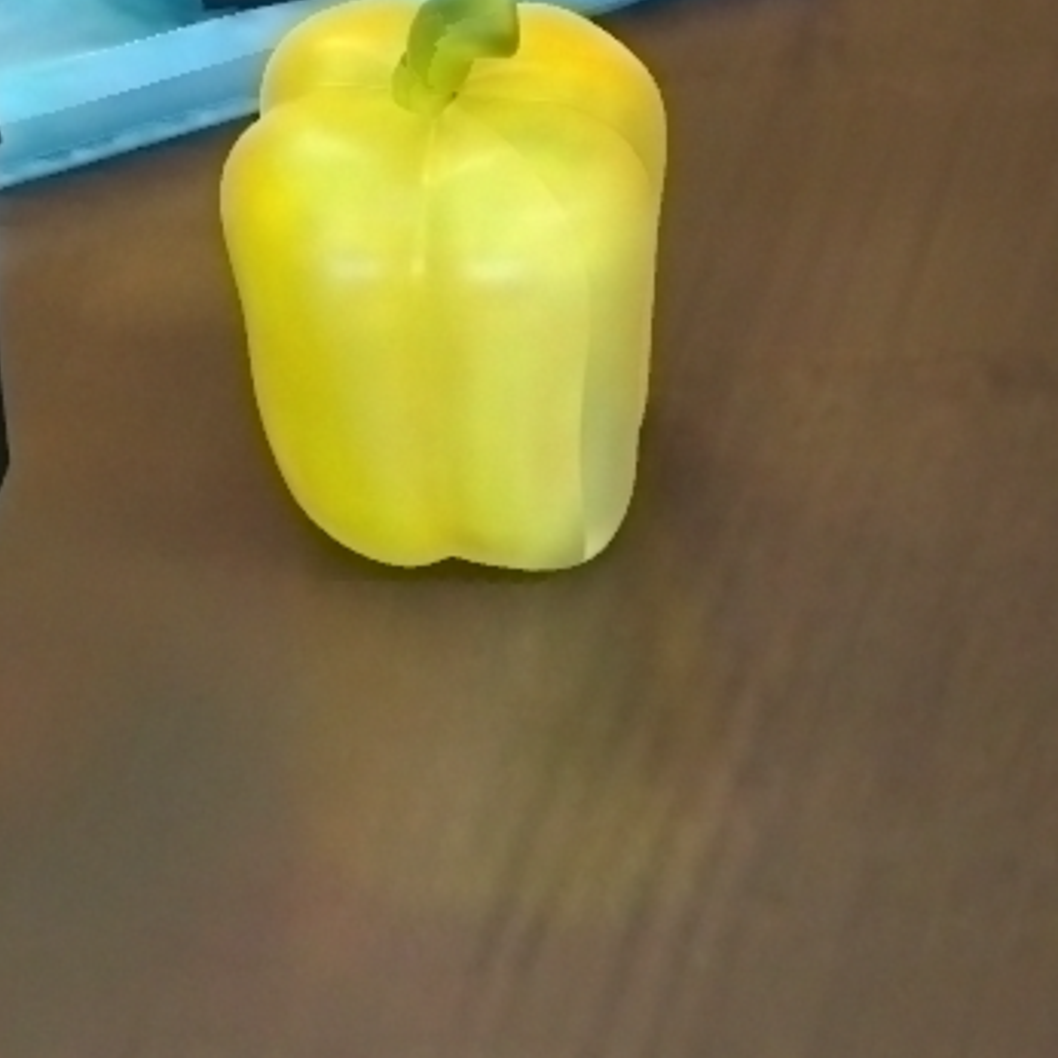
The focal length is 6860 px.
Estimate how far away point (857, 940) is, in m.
0.69
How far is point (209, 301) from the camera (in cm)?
77.9
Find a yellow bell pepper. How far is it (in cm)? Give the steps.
Position in the image: (484, 188)
Opposite edges: (229, 261), (653, 272)
Apparent size = √((653 - 229)² + (272 - 261)²) = 424 px
Physical size ≈ 4.5 cm
Distance = focal length × physical size / apparent size = 6860 × 4.5 / 424 = 72.8 cm
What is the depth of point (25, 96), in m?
0.79
